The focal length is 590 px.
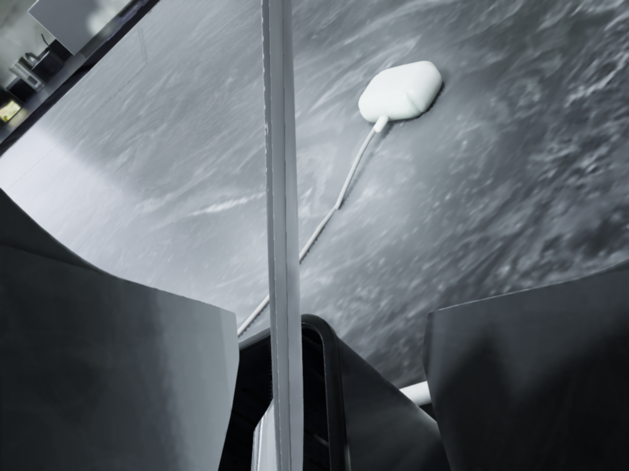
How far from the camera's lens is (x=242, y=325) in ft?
1.221

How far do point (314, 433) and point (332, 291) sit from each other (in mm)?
154

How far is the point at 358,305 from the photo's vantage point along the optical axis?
315mm

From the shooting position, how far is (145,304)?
0.058 metres

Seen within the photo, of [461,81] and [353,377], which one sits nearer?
[353,377]

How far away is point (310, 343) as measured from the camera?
0.156m

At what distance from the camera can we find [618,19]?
12.88 inches

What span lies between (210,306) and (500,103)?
30.1 cm

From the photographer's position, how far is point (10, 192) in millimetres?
1163

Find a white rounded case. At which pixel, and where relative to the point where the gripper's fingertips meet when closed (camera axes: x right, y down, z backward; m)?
(394, 86), offset (0.050, -0.118, -0.279)

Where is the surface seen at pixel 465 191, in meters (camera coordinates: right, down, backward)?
(0.081, -0.024, -0.318)

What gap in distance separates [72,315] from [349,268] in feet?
0.982

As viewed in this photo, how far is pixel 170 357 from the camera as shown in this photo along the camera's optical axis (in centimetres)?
6.7

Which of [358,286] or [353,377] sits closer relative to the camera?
[353,377]

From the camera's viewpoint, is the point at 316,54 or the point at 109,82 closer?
the point at 316,54

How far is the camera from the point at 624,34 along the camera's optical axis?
1.038 feet

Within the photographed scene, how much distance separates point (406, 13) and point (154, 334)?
0.502 metres

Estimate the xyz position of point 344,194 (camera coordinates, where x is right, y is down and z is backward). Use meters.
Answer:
(0.019, -0.026, -0.384)
